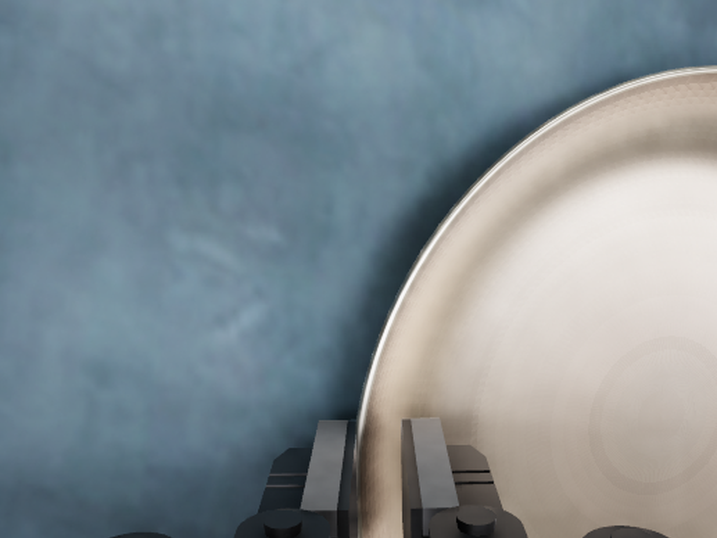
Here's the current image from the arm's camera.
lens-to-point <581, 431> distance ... 17.4 centimetres
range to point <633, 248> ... 17.0 centimetres
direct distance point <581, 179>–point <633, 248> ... 1.9 centimetres
